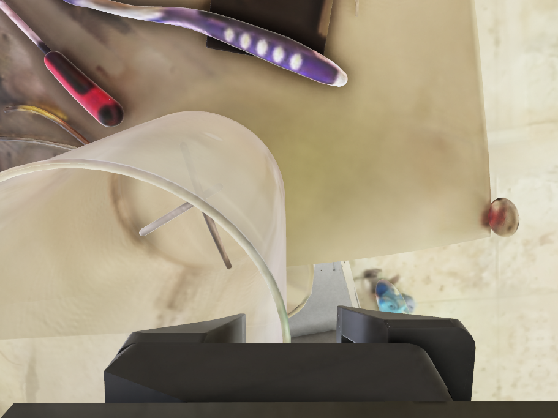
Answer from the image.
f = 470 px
Operator: Is the thin brown-grey rod leftwards compared to the claw? True or false?
Robot: true
Operator: Relative move from jaws to pixel (488,218)? Tell me briefly.
Robot: Should be 5.3 in right, 0.4 in up and 5.5 in forward.
Operator: how far away is the thin brown-grey rod from the camera in this shot
Tell me briefly.
Robot: It's roughly 12.8 in from the lens.
Operator: Aligning with pixel (318,42). Lateral correction? Vertical correction? Tell me briefly.
Robot: Go 0.7 in right and 4.8 in up.
Operator: Let me know the depth of pixel (318,42). Tell me briefly.
Robot: 11.1 in or so.
